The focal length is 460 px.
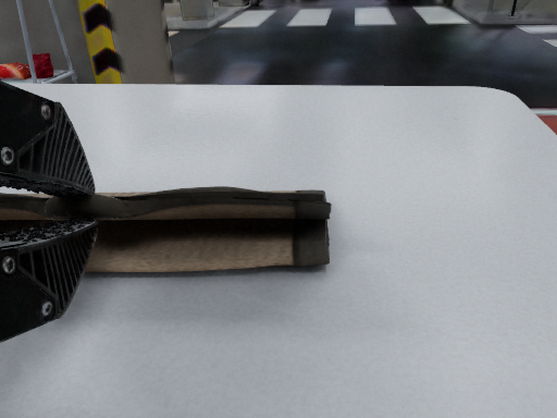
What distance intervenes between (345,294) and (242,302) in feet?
0.150

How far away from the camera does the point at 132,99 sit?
479mm

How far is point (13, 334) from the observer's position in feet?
0.425

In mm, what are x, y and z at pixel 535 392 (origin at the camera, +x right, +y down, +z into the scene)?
(88, 63, 157)

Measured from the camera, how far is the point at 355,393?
0.522 ft

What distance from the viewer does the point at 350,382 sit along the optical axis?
0.163m

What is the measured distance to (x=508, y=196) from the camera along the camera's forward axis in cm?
27.6

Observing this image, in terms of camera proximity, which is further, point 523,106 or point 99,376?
point 523,106

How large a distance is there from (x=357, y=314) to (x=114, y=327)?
0.332 feet

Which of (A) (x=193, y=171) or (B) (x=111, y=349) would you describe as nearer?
(B) (x=111, y=349)

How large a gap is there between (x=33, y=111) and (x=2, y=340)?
6.6cm

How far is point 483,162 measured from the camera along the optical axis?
1.043ft

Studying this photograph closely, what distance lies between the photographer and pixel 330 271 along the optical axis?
0.716ft

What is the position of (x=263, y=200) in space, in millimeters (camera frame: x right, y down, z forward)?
(-7, -4, 206)

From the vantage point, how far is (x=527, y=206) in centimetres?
26.5

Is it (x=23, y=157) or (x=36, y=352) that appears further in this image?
(x=36, y=352)

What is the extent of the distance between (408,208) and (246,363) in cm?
14.2
